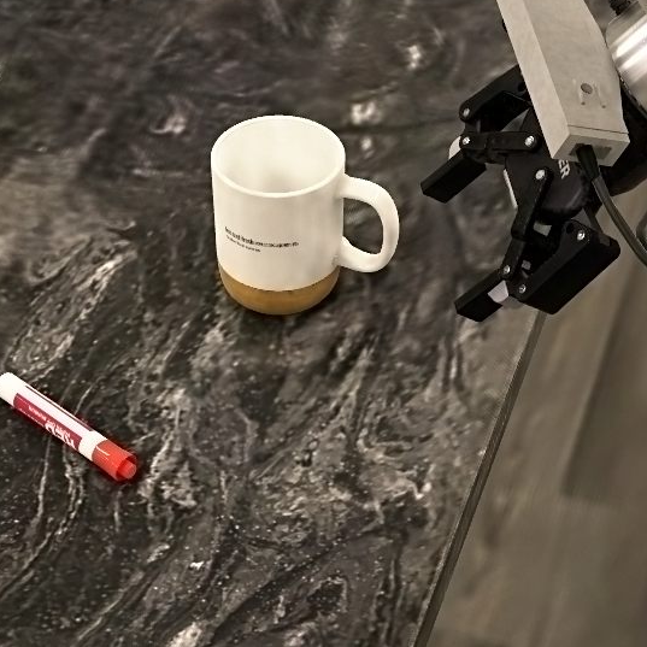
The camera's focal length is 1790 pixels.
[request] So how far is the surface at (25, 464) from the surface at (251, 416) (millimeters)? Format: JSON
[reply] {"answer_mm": 148}
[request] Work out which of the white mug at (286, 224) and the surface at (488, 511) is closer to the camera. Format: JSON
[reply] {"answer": "white mug at (286, 224)"}
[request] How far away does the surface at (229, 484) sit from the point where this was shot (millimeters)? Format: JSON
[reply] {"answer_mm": 1124}
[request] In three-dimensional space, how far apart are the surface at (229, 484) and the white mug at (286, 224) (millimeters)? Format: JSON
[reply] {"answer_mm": 175}
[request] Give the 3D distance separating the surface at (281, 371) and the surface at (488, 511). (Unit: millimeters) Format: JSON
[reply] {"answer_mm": 1236}
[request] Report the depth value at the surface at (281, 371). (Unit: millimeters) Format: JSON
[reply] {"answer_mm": 1198}
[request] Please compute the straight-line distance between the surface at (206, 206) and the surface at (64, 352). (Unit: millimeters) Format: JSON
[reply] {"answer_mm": 178}
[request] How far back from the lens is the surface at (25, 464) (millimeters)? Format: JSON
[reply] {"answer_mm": 1137}
